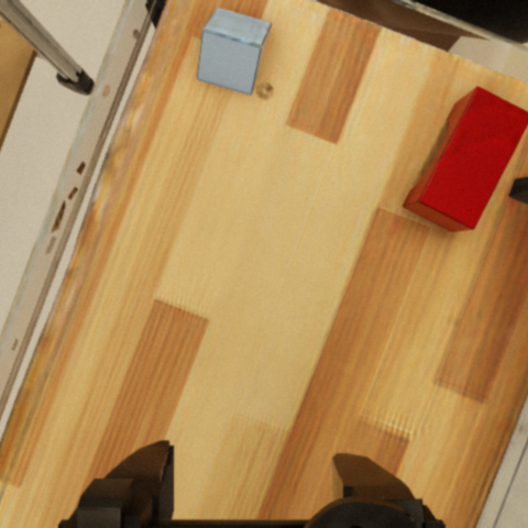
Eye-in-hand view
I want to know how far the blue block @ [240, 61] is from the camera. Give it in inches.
11in

